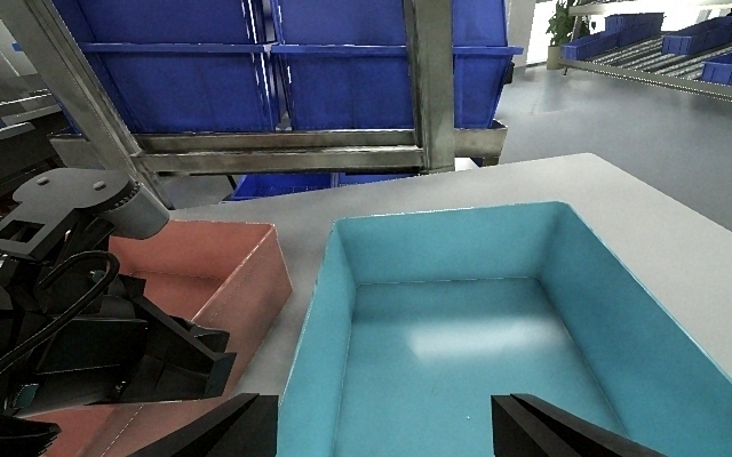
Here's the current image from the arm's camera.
Operator: Depth check: which is nearer the camera, pixel (9, 134) or pixel (485, 219)?
A. pixel (485, 219) B. pixel (9, 134)
Robot: A
Operator: What distance is there between pixel (378, 231) and pixel (265, 46)?
A. 47 centimetres B. 27 centimetres C. 15 centimetres
Robot: A
Operator: For this photo, is pixel (378, 231) or pixel (344, 206) closer to the camera?
A. pixel (344, 206) B. pixel (378, 231)
Robot: B
Operator: how far away is pixel (469, 50) from the camera in this shot
A. 34 centimetres B. 90 centimetres C. 55 centimetres
Robot: C
